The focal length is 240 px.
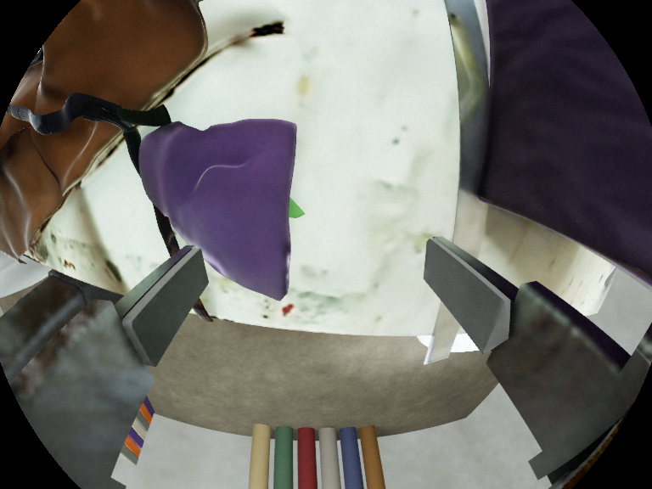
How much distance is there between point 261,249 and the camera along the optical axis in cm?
15.1

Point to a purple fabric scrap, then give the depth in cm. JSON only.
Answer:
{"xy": [209, 208], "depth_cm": 12.7}

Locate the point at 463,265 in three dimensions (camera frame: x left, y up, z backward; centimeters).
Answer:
(-3.7, -0.6, -5.8)

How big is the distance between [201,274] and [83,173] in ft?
0.496

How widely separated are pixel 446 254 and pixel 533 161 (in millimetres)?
117

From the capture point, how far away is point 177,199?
0.412ft

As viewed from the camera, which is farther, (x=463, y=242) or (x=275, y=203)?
(x=463, y=242)

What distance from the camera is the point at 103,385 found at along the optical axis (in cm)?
2.6

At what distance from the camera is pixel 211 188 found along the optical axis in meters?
0.121

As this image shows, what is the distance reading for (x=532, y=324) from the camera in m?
0.034

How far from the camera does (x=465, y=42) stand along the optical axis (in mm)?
115

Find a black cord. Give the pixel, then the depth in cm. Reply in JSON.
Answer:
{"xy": [107, 117], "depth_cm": 8.4}

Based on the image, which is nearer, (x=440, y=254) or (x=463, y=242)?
(x=440, y=254)

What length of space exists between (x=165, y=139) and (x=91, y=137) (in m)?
0.067

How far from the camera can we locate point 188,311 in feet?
0.203

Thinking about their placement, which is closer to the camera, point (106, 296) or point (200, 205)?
point (200, 205)

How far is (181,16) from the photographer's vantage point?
0.219 ft

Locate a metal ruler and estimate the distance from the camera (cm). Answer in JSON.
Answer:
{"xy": [468, 183], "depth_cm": 15.8}

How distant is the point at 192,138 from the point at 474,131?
19.8 cm

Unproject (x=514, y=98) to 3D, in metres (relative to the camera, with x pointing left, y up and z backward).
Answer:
(-0.132, 0.103, -0.108)
